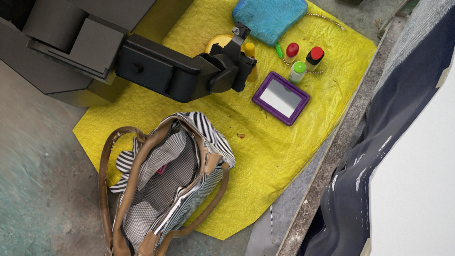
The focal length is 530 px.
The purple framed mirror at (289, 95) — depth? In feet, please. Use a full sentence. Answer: The depth of the purple framed mirror at (289, 95) is 4.2 ft.
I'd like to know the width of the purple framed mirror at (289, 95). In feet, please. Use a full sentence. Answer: The width of the purple framed mirror at (289, 95) is 0.4 ft.
